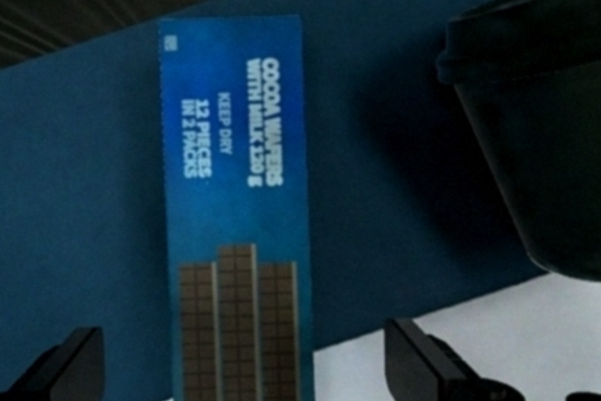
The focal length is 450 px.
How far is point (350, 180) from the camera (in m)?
0.212
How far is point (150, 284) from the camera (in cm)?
21.4
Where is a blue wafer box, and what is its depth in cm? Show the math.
Pixel: (256, 129)
Edge pixels: (167, 245), (308, 240)
Size in the image = √((308 − 167)² + (245 − 240)²) = 141 px
True size ≈ 5.1 cm
Distance from the camera = focal length × true size / size in the image = 450 × 5.1 / 141 = 16.3 cm
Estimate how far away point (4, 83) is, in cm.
21.1
